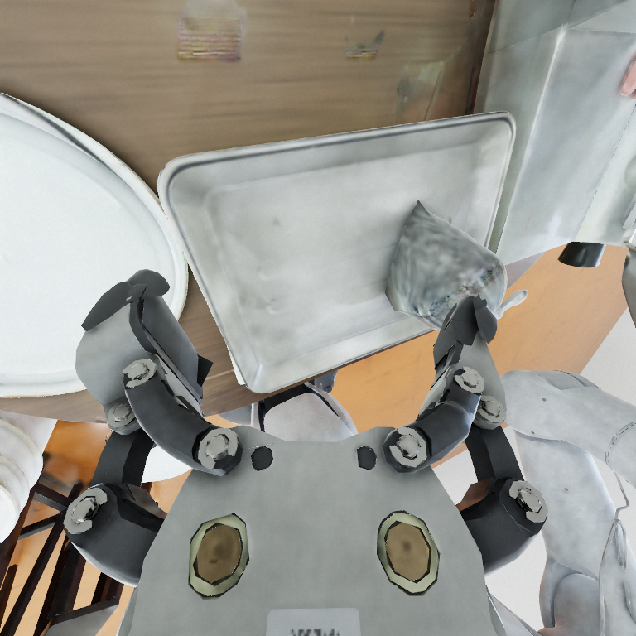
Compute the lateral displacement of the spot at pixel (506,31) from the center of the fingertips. 8.1 inches right
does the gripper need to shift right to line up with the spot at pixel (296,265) no
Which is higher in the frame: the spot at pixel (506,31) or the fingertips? the spot at pixel (506,31)
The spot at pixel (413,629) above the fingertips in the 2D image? no
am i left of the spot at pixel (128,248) no
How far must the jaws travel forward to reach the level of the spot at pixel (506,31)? about 12.4 inches
